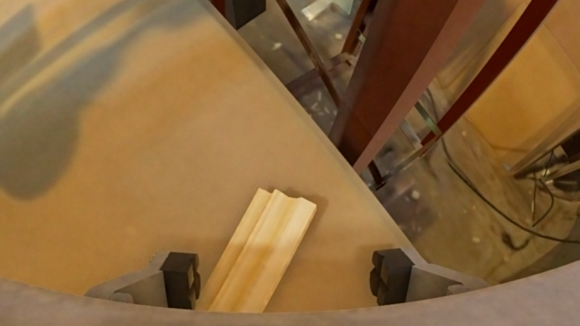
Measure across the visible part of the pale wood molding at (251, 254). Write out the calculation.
Real size ≈ 2.3 cm
Edges: (229, 242), (284, 273)
Size in pixels = sqrt((284 - 229)^2 + (273 - 242)^2) = 63 px
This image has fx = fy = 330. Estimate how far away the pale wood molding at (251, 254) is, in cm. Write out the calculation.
Depth = focal length * real size / size in pixels = 330 * 2.3 / 63 = 12.0 cm
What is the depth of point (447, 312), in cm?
5.6
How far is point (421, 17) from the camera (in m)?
0.124
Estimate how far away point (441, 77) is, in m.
1.039
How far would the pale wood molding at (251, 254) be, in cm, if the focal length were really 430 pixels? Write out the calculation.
Depth = focal length * real size / size in pixels = 430 * 2.3 / 63 = 15.7 cm
